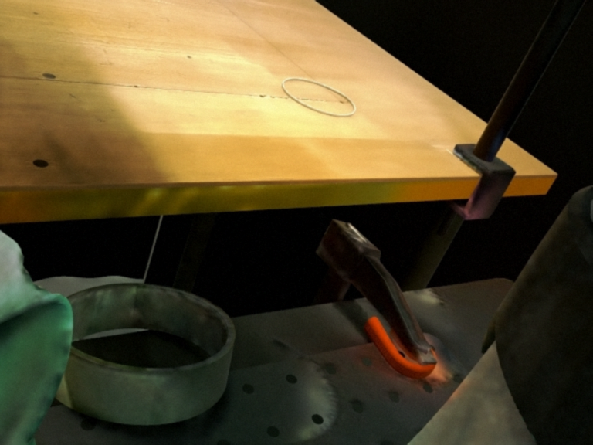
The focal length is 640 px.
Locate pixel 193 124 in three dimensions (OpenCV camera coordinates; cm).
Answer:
(-8.2, -7.8, 51.5)

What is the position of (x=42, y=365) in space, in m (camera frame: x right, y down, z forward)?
(-0.062, 0.035, 0.157)

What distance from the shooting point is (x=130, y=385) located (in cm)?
25.4

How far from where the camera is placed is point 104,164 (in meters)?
0.422

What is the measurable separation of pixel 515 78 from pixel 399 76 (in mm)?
244

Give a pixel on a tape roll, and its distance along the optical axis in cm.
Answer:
[185, 309], 32.6 cm

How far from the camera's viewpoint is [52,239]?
4.887 feet

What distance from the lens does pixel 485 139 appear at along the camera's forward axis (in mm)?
639

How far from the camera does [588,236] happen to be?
12.5cm

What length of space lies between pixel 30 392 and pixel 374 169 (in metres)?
0.433

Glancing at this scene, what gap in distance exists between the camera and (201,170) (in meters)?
0.459

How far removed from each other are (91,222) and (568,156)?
1.065 meters

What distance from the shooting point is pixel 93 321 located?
316 mm

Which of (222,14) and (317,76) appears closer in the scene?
(317,76)

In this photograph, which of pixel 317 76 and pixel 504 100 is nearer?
pixel 504 100

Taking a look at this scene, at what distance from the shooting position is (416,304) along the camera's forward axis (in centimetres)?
43.9

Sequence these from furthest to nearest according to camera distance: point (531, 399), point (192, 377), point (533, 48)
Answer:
point (533, 48)
point (192, 377)
point (531, 399)

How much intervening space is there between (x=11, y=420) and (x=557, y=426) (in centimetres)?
12.8
